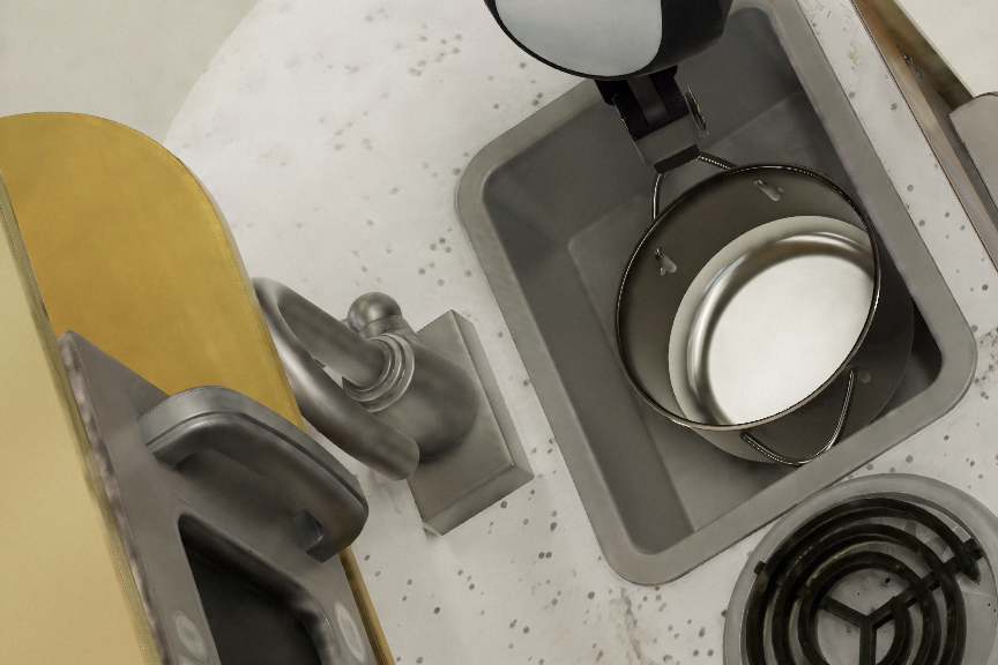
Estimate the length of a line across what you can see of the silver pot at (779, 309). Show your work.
Actual size ≈ 13.6 cm
Edges: (626, 262), (908, 357)
Size in pixels = √((908 - 626)² + (357 - 262)²) = 298 px
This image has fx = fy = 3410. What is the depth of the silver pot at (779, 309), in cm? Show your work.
Depth = focal length · actual size / size in pixels = 3410 · 13.6 / 298 = 155.6 cm
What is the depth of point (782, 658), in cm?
139.5
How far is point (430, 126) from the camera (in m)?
1.617
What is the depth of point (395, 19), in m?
1.654
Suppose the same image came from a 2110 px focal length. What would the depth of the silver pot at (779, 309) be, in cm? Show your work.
Depth = focal length · actual size / size in pixels = 2110 · 13.6 / 298 = 96.3 cm
